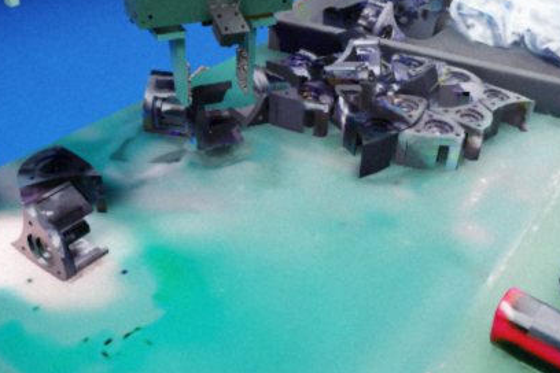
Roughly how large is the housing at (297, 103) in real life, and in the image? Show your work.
True span: about 6.9 cm
Endpoints: (269, 99), (329, 109)
Span in pixels = sqrt((329 - 269)^2 + (109 - 99)^2) = 61 px
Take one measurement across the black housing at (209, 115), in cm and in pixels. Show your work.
True span: about 6.2 cm
Endpoints: (203, 85), (216, 146)
Span in pixels = sqrt((216 - 203)^2 + (146 - 85)^2) = 62 px
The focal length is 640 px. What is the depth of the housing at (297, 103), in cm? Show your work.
Depth = focal length * true span / span in pixels = 640 * 6.9 / 61 = 72.4 cm
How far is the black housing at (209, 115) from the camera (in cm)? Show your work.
Depth = focal length * true span / span in pixels = 640 * 6.2 / 62 = 64.0 cm
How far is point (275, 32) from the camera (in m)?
0.874
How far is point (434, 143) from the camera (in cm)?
65.5
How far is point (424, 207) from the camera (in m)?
0.617
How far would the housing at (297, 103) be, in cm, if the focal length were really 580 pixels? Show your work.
Depth = focal length * true span / span in pixels = 580 * 6.9 / 61 = 65.6 cm
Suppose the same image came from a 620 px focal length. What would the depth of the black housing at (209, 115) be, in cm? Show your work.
Depth = focal length * true span / span in pixels = 620 * 6.2 / 62 = 62.0 cm
